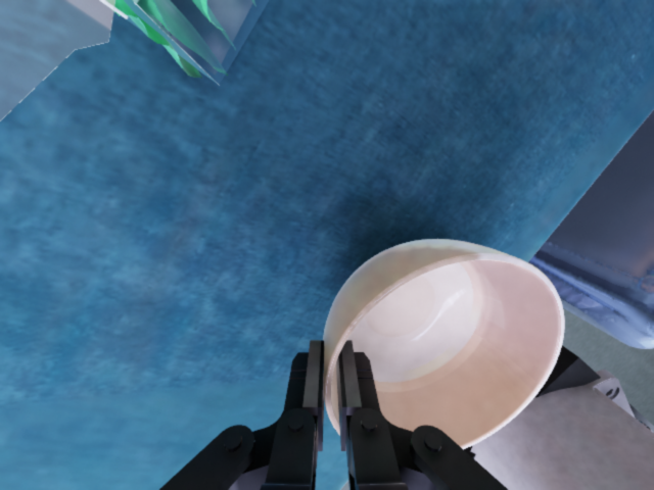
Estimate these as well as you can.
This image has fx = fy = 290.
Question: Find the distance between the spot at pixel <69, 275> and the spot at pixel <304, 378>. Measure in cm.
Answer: approx 13.6 cm

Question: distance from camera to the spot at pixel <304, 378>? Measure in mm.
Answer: I'd say 116 mm.

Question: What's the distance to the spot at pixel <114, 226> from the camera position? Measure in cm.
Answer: Depth: 14.9 cm.

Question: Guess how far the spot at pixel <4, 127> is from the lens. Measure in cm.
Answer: 12.6 cm or so.

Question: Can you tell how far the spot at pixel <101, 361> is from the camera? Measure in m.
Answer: Depth: 0.173 m.

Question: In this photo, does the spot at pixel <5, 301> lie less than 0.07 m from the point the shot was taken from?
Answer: No

